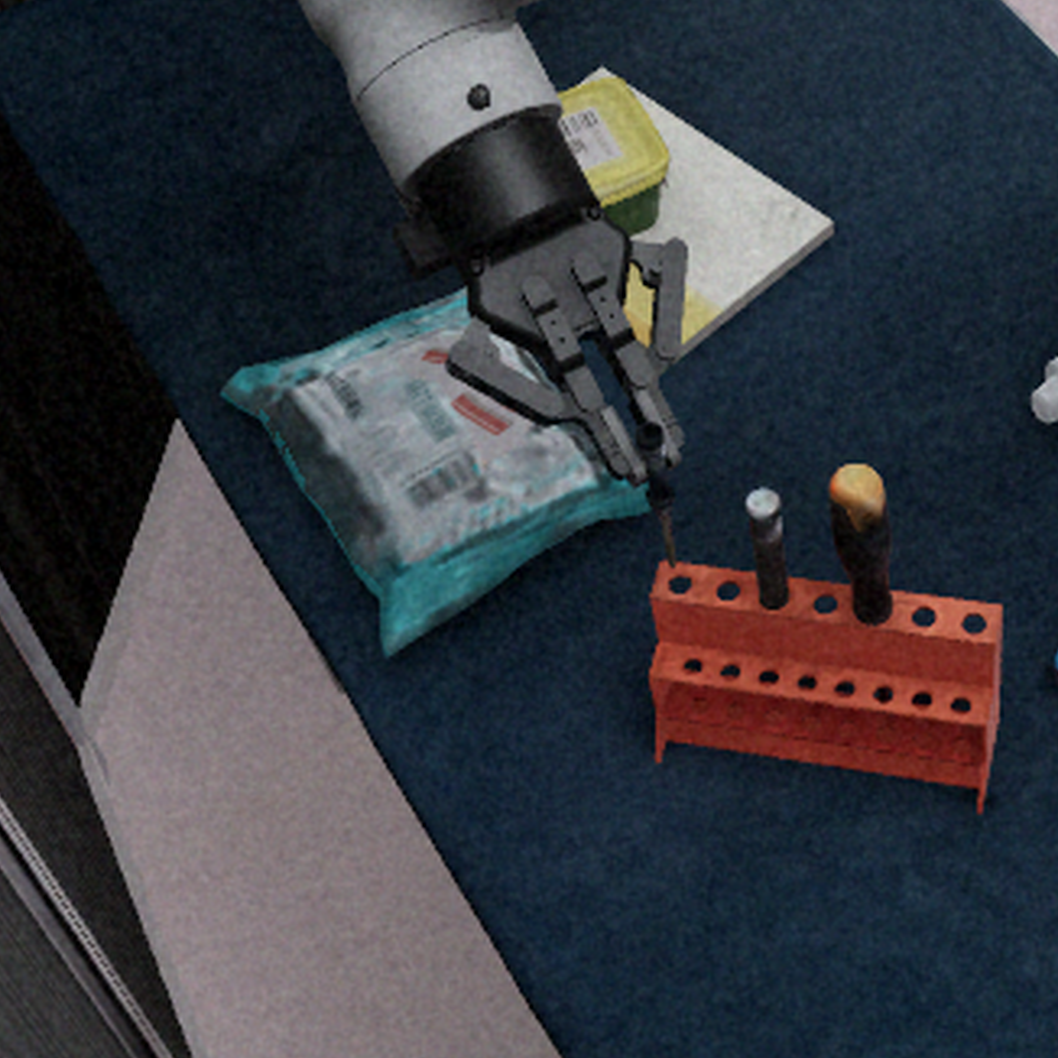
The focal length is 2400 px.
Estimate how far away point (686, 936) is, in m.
1.213
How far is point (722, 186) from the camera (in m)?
1.507
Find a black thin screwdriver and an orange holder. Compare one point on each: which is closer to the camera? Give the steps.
Black thin screwdriver: at (657, 481), depth ≈ 113.4 cm
Orange holder: at (822, 709), depth ≈ 125.5 cm
Depths: 113.4 < 125.5
Answer: black thin screwdriver
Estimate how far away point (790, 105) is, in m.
1.561
